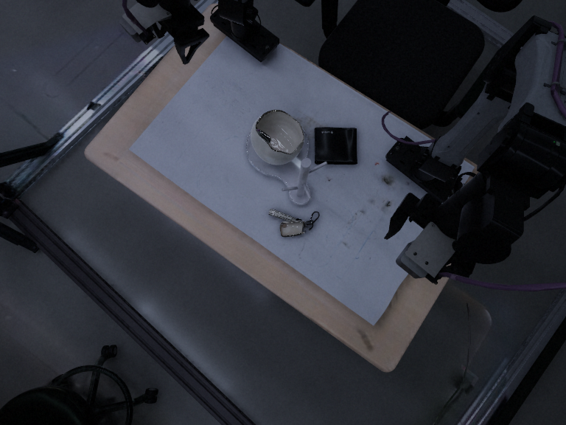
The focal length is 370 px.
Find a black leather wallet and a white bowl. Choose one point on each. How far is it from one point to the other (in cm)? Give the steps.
Black leather wallet: at (327, 139), depth ≈ 98.5 cm
White bowl: at (276, 146), depth ≈ 98.2 cm
Gap across the image ≈ 13.7 cm
Depth gap = 98.5 - 98.2 = 0.3 cm
Straight-line distance = sqrt(gap across the image^2 + depth gap^2) = sqrt(13.7^2 + 0.3^2) = 13.7 cm
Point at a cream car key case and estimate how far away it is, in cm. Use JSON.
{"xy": [287, 230], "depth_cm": 93.7}
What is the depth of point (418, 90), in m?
1.250
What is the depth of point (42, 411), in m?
1.044
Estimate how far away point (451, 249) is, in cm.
52.3
